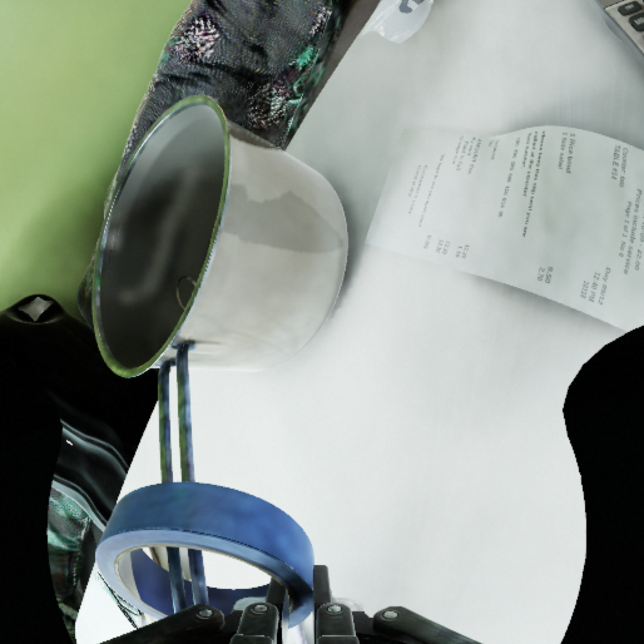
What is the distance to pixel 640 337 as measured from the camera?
1.4 cm

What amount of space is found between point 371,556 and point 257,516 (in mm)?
110

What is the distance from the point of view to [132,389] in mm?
647

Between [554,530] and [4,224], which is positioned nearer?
[554,530]

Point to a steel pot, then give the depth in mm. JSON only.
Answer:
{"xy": [246, 325], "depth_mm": 209}

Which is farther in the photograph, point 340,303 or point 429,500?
point 340,303

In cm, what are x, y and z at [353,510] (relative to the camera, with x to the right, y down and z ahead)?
(1.9, 11.0, 22.5)

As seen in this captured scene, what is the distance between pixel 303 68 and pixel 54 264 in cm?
65.7

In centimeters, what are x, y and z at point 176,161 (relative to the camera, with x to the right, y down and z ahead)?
(-10.7, -12.0, 27.7)

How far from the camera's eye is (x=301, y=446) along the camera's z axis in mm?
258

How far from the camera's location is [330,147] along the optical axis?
0.916 ft

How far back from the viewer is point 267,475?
27.5 cm

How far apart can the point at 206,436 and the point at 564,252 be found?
295mm

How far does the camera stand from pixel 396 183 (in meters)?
0.236

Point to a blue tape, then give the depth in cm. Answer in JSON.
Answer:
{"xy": [203, 510], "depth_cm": 13.2}

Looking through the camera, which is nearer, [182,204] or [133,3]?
[182,204]

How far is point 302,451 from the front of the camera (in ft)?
0.843

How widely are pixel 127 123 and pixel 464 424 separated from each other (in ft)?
2.675

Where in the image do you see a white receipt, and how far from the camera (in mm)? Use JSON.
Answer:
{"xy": [622, 226], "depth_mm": 140}

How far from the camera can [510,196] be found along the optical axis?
17.9cm
